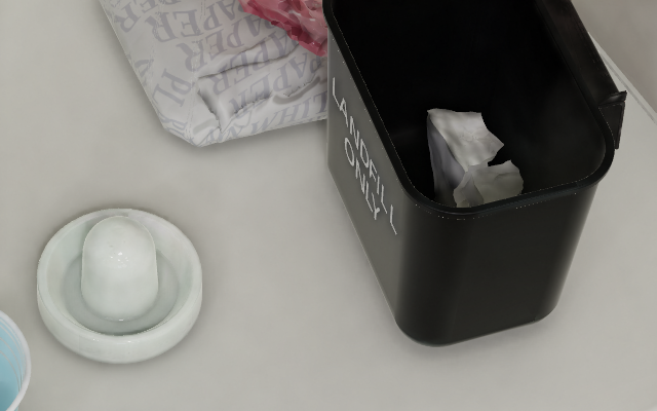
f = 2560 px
(1) Q: distance between the waste paper located at column 468, row 132 and the white juicer located at column 107, row 257? Answer in a sentence.
Solution: The vector from the waste paper located at column 468, row 132 to the white juicer located at column 107, row 257 has a length of 23 centimetres.
(2) Camera distance of pixel column 292, row 307? Answer in a sentence.
Solution: Pixel column 292, row 307 appears at a camera distance of 156 centimetres.
(3) What depth would a depth sensor at the camera report for the white juicer located at column 107, row 257? Answer in a sentence.
Solution: Looking through the camera, the white juicer located at column 107, row 257 is about 150 centimetres away.
(4) how far is it pixel column 628, row 27 to pixel column 428, row 202
Answer in a sentence.
Solution: Pixel column 428, row 202 lies at a distance from pixel column 628, row 27 of about 30 centimetres.
